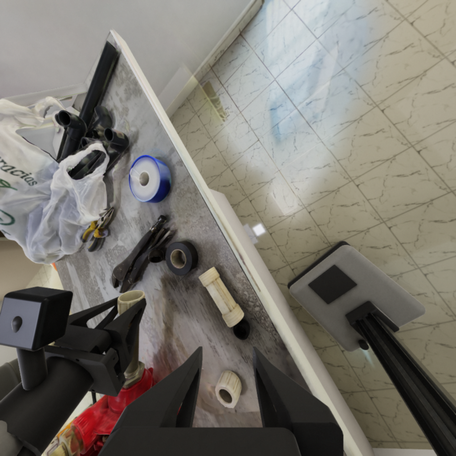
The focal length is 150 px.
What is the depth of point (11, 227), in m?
0.373
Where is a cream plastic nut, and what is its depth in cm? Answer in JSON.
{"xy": [228, 397], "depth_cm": 24.9}
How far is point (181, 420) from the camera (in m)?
0.094
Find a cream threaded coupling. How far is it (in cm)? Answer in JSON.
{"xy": [209, 278], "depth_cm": 23.1}
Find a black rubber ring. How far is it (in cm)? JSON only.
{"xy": [244, 322], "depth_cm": 23.3}
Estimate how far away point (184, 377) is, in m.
0.085
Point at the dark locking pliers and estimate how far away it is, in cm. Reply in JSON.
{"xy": [123, 271], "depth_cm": 33.4}
